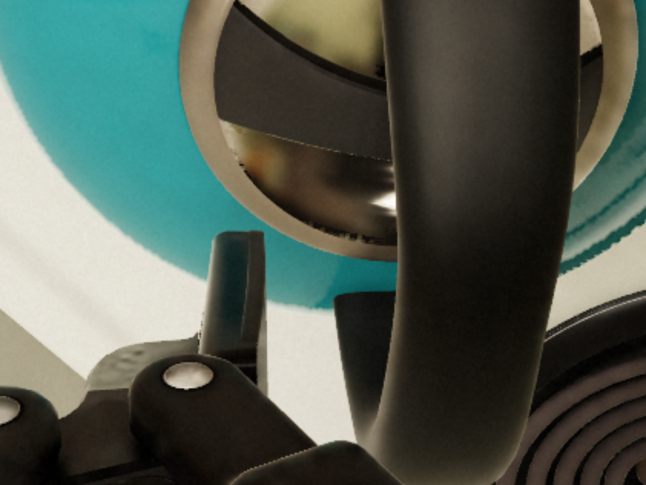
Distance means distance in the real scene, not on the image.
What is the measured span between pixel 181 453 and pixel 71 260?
0.322m

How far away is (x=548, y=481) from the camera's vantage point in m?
0.519

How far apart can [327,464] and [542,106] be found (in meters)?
0.081

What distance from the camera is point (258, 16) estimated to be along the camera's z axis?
23.5cm

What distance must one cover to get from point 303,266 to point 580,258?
0.071 meters

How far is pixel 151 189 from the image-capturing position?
26.6cm

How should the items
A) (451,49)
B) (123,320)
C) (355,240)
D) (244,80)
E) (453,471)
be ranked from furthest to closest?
(123,320) > (355,240) > (244,80) > (453,471) > (451,49)

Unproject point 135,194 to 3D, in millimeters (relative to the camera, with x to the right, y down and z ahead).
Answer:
(-43, -11, 270)

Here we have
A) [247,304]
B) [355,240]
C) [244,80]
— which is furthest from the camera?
[355,240]

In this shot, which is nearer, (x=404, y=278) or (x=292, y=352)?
(x=404, y=278)

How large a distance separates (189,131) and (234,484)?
0.159 meters

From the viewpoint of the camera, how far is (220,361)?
0.120 meters

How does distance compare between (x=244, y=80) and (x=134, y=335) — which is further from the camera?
(x=134, y=335)

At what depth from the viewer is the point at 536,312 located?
0.174m

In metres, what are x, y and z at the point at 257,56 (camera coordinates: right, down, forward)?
(-0.013, -0.036, 0.226)

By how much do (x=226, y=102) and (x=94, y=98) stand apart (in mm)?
34

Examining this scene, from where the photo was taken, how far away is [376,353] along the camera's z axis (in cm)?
27.2

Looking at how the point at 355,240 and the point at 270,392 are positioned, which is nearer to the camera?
the point at 355,240

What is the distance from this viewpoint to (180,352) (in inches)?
5.19

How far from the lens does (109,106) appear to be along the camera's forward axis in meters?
0.253

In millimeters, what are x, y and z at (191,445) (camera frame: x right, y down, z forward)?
(-12, 18, 106)

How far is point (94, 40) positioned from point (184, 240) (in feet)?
0.182

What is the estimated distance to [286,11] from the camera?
0.238 m
